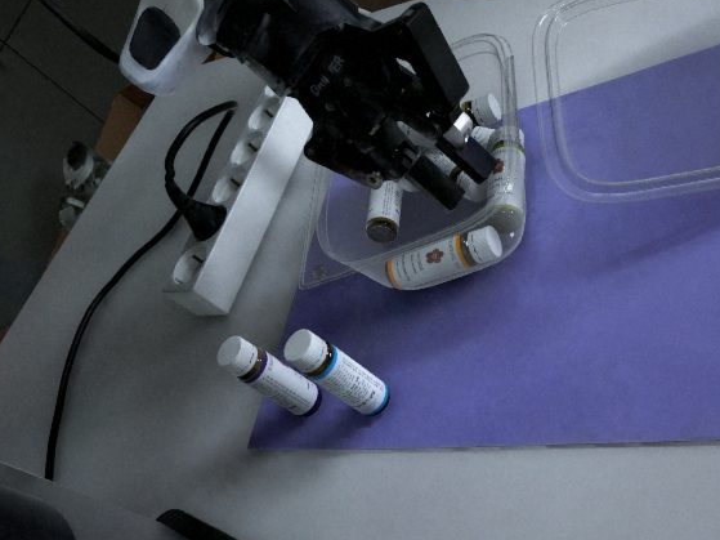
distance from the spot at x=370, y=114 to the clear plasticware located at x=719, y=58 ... 209mm
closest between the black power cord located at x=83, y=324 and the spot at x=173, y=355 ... the spot at x=173, y=355
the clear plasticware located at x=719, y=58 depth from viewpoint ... 410mm
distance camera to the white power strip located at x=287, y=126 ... 674mm
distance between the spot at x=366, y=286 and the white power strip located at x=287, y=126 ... 222mm
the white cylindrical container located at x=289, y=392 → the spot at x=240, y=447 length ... 80mm
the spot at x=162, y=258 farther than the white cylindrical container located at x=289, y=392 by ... 275mm
